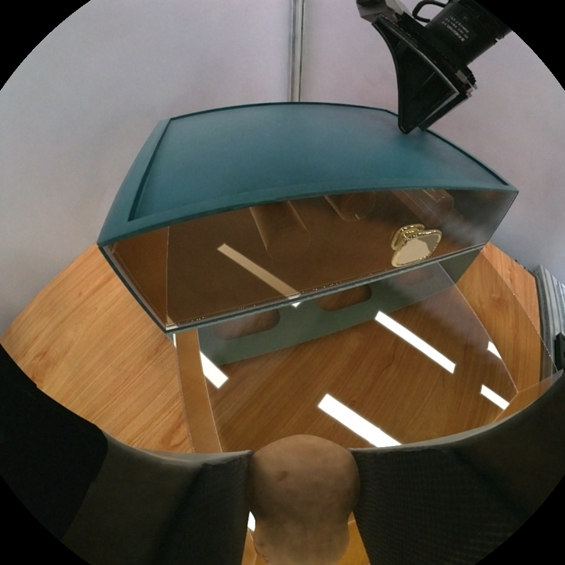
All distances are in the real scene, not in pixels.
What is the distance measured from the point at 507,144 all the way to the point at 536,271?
0.30 meters

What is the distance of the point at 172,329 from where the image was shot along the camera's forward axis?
0.13m

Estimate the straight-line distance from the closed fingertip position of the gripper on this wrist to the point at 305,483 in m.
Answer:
0.03

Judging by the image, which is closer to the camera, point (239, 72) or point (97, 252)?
point (97, 252)

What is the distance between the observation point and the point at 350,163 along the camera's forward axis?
11.9 centimetres

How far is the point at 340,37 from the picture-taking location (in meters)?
0.31

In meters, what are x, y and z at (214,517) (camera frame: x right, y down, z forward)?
(-0.010, 0.035, 0.021)

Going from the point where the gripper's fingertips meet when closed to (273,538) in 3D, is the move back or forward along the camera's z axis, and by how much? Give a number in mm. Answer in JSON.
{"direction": "back", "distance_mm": 31}

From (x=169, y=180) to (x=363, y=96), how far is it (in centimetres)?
52.4

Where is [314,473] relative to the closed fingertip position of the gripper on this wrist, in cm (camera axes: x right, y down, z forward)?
(0.2, -0.8, -2.3)

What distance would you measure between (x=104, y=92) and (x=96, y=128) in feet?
0.19

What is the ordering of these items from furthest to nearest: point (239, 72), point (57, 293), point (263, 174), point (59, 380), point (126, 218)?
1. point (239, 72)
2. point (57, 293)
3. point (59, 380)
4. point (263, 174)
5. point (126, 218)

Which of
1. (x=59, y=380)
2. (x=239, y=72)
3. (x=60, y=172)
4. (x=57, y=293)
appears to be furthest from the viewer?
(x=239, y=72)

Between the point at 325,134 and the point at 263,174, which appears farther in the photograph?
the point at 325,134

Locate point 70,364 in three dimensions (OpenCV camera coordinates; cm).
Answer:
(-25.4, 9.9, 18.9)

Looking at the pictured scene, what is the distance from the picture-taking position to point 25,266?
21.3 cm

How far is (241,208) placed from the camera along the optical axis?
85 mm

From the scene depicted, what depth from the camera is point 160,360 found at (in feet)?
0.68

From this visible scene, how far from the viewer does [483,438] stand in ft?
0.06

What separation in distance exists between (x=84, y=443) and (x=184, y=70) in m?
0.48

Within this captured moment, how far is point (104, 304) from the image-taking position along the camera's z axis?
24.3 cm

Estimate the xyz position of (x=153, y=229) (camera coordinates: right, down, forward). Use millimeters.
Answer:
(-49, -20, 79)

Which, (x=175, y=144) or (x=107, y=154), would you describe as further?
(x=107, y=154)

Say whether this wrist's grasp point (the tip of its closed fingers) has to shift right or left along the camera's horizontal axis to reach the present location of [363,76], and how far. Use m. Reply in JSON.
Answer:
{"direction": "right", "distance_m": 0.173}

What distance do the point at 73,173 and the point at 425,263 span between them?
465mm

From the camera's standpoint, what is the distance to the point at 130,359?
0.20 meters

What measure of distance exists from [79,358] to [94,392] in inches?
2.05
